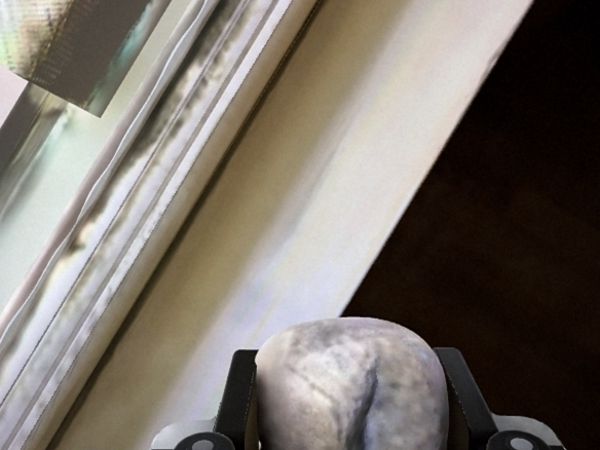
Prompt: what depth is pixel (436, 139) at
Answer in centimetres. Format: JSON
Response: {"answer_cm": 27}

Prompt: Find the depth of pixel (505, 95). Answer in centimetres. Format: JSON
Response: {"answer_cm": 95}

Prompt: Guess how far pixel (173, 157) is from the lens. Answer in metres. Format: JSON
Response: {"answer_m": 0.22}

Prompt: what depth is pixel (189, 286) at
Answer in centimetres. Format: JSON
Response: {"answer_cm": 27}

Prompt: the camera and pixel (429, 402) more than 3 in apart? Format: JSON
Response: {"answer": true}

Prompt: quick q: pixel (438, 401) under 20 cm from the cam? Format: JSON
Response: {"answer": true}

